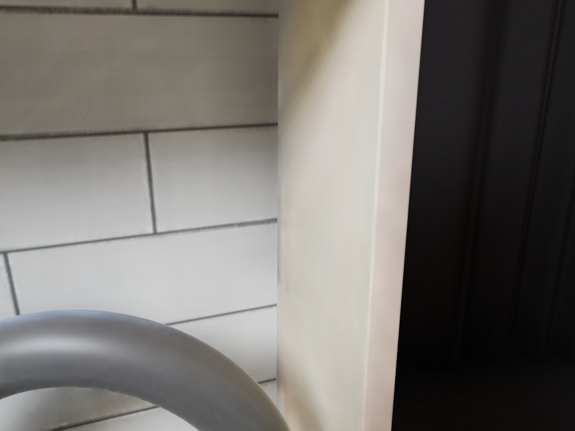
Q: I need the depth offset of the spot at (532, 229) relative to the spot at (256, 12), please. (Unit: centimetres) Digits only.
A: 105
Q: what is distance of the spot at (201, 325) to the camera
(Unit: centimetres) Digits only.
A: 19
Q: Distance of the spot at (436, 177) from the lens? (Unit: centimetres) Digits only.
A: 111
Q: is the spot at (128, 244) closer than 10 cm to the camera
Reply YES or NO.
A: NO
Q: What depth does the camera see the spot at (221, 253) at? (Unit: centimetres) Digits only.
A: 18
